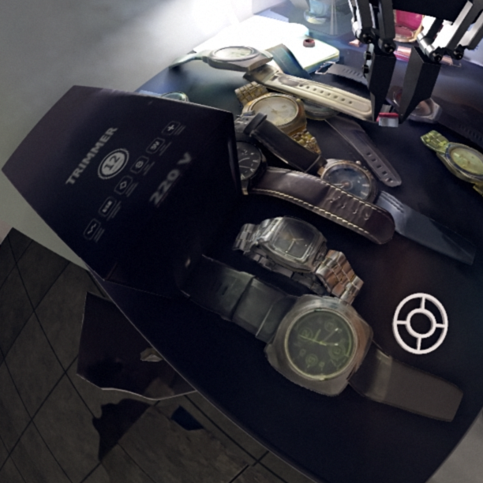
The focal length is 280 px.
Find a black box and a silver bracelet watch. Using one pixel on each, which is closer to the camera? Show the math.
Black box: at (171, 184), depth ≈ 12.4 cm
Silver bracelet watch: at (282, 234), depth ≈ 18.0 cm
Depths: 12.4 < 18.0
Answer: black box
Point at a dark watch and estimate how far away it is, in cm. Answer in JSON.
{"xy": [391, 181], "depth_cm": 20.2}
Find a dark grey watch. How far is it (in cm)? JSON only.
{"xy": [426, 110], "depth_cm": 22.9}
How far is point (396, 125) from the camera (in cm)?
17.3
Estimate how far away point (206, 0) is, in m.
0.283
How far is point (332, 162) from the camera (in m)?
0.206
